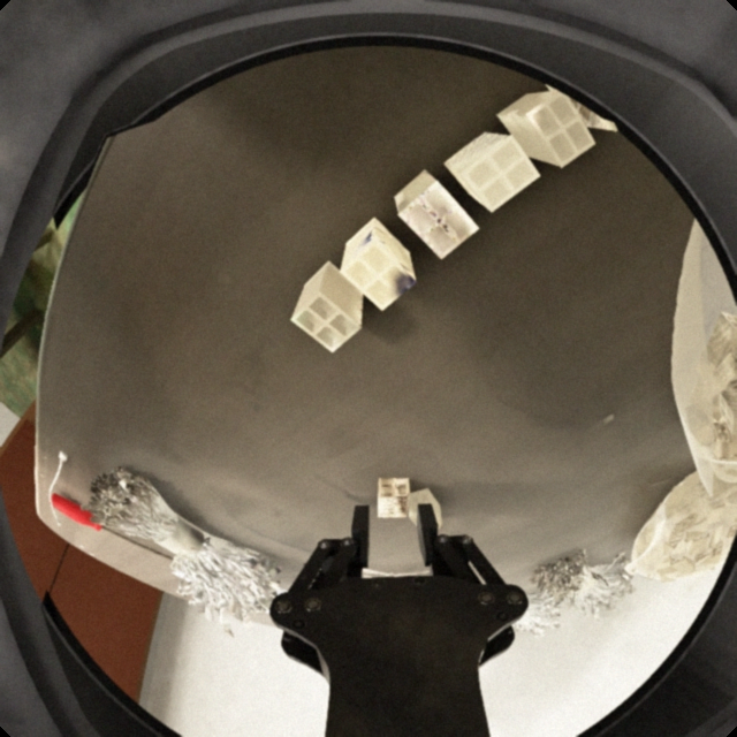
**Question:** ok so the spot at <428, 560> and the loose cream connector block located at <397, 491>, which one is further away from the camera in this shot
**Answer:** the loose cream connector block located at <397, 491>

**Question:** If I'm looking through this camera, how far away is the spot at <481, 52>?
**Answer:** 1.1 centimeters

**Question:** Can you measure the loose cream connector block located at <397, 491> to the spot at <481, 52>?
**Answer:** 20.2 centimeters

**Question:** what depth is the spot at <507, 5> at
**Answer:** 1.1 centimeters

